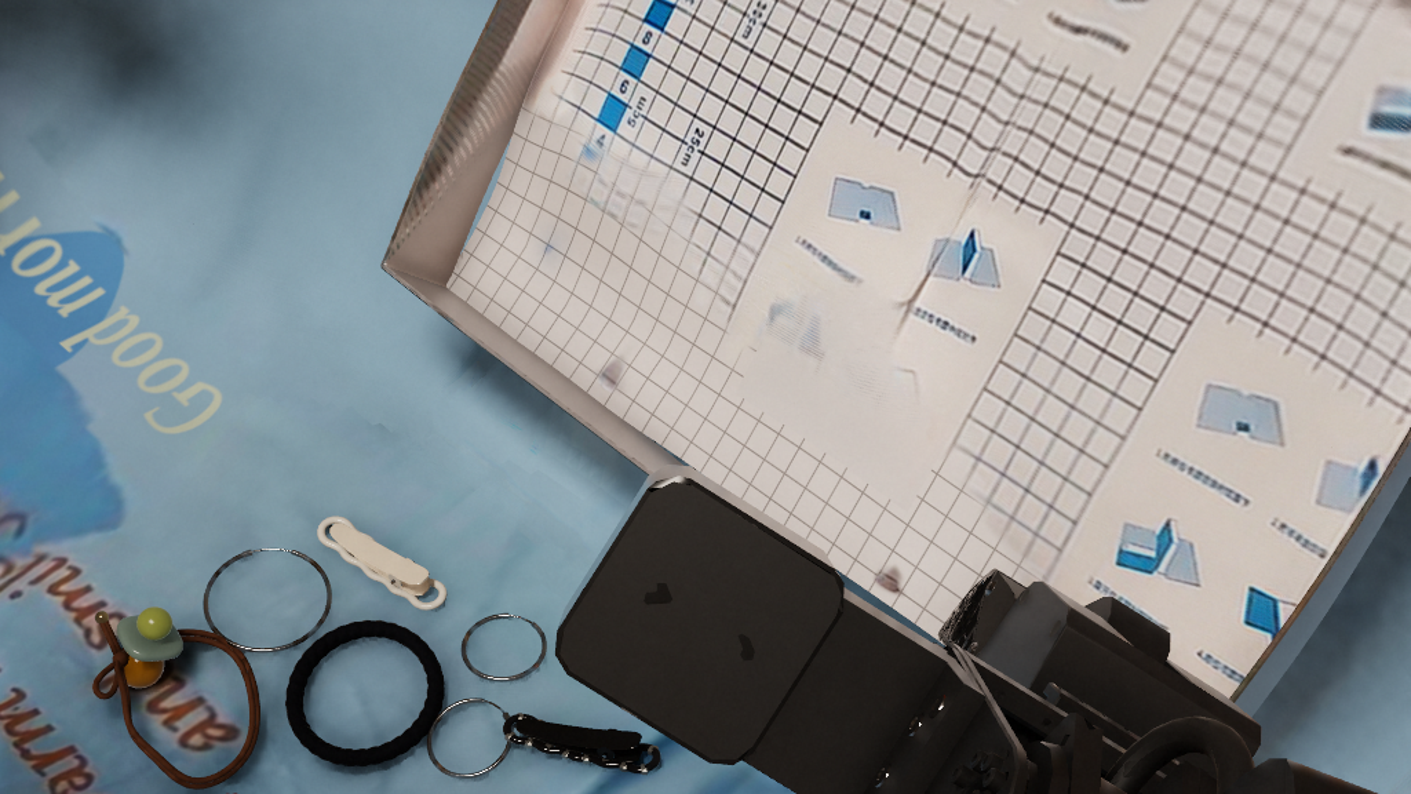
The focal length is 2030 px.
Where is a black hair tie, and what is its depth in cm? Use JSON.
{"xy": [436, 689], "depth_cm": 71.0}
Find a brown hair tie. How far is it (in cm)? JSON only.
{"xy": [156, 636], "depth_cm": 69.6}
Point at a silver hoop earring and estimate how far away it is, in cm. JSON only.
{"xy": [207, 615], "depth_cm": 72.9}
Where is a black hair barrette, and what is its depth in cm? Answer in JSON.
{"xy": [626, 746], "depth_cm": 68.3}
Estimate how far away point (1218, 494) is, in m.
0.600
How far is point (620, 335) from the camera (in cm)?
73.0
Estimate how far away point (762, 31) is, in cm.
69.9
